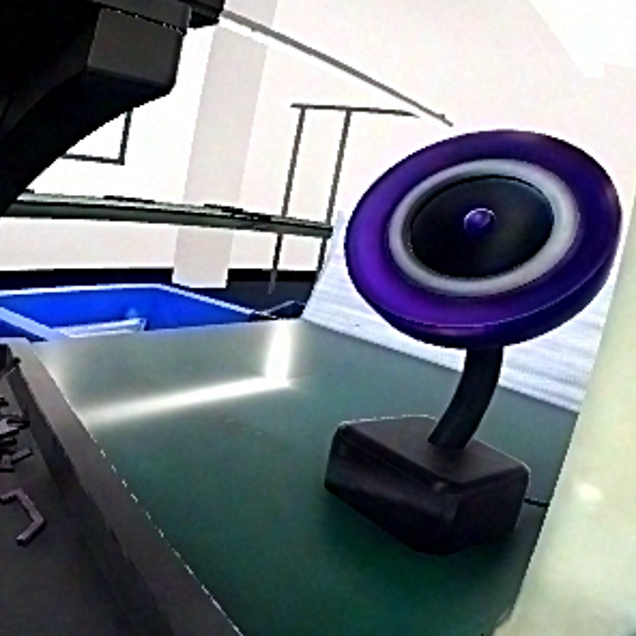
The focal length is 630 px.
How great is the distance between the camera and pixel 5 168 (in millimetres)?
124

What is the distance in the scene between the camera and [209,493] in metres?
0.26

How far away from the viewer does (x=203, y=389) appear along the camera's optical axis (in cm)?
40.1

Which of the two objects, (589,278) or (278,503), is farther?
(278,503)

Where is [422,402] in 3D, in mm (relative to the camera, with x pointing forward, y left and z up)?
(460, -77, -62)

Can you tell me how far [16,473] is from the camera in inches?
8.57

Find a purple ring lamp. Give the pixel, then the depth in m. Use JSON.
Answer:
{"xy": [503, 196], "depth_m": 0.266}

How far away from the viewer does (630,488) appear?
0.13m

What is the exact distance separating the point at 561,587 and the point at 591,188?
0.17m

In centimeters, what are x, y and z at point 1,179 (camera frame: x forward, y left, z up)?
(12.7, 7.0, 3.3)

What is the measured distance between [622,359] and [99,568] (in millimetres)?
156

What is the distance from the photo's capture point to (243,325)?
2.053ft

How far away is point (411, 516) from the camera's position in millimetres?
241

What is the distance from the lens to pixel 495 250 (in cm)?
24.9

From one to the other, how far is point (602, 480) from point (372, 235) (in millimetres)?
165

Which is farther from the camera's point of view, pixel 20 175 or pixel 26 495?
pixel 26 495

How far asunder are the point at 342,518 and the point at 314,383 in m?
0.21

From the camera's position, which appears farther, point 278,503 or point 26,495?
point 278,503
